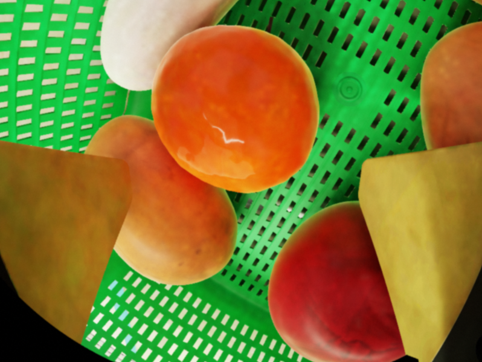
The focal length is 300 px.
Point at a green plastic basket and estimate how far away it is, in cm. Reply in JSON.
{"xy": [343, 80], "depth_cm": 12.0}
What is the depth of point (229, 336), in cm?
16.5
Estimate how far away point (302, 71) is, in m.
0.09
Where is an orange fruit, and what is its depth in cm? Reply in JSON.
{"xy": [208, 121], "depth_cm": 8.0}
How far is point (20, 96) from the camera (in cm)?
9.9
